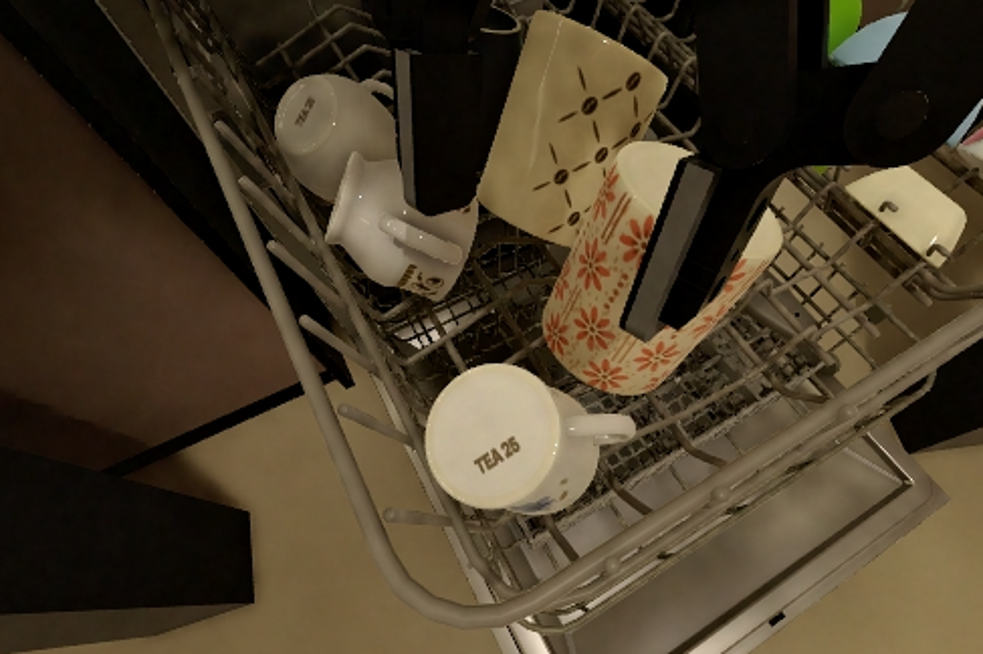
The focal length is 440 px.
Prompt: Which one's nearer, the cream bowl seen at x=923, y=227 or the dishwasher rack seen at x=838, y=412? Reply in plain English.
Response: the dishwasher rack

Prompt: Hey, how wide's the white cup seen at x=556, y=447? Answer in inches. Reply in plain English.
Response: Maybe 1.9 inches.

Prompt: The white cup seen at x=556, y=447 is how far from the camera? Answer in inches. Reply in plain English.
Response: Estimated at 6.2 inches.

